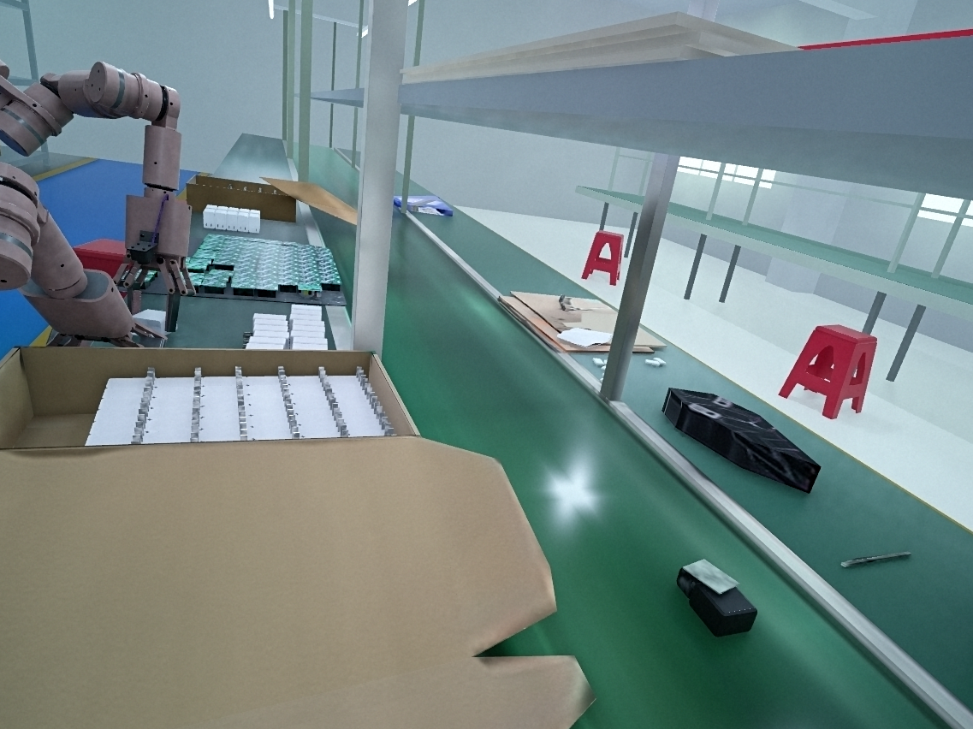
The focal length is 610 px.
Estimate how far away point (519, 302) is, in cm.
156.7
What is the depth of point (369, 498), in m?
0.557
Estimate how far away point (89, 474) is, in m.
0.494
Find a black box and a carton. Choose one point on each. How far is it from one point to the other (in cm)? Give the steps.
Black box: pixel (771, 452), depth ~ 87.0 cm
Carton: pixel (270, 199), depth ~ 203.2 cm
Gap in the image plane ~ 142.2 cm
Depth gap = 203.2 - 87.0 = 116.2 cm
Total distance = sqrt(gap in the image plane**2 + depth gap**2) = sqrt(142.2**2 + 116.2**2) = 183.6 cm
